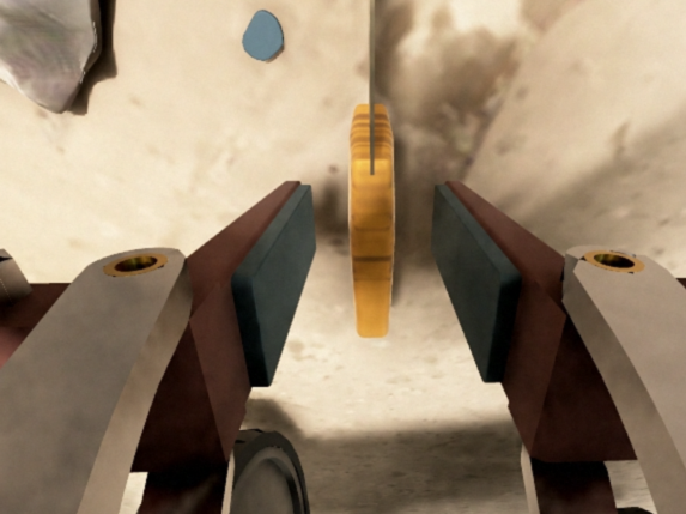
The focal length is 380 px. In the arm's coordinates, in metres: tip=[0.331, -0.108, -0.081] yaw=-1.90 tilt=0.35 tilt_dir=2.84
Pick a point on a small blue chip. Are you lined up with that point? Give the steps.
Small blue chip: at (265, 40)
Going straight down, the gripper lands at: (373, 205)
Offset right in the image ≈ -0.032 m
Offset up in the image ≈ 0.034 m
Image right, in the arm's axes = (cos(yaw), sin(yaw)) = (cos(-1.90), sin(-1.90)) = (-0.323, -0.946)
Image up, in the arm's axes = (-sin(yaw), cos(yaw)) = (0.946, -0.323)
Move = offset right · image right + offset up · image up = -0.032 · (-0.323, -0.946) + 0.034 · (0.946, -0.323) = (0.042, 0.019) m
Target = tip + move = (0.331, -0.108) + (0.042, 0.019) = (0.373, -0.089) m
Distance to move = √(0.042² + 0.019²) = 0.046 m
Lined up (within 0.02 m)? 0.046 ≥ 0.02, so no
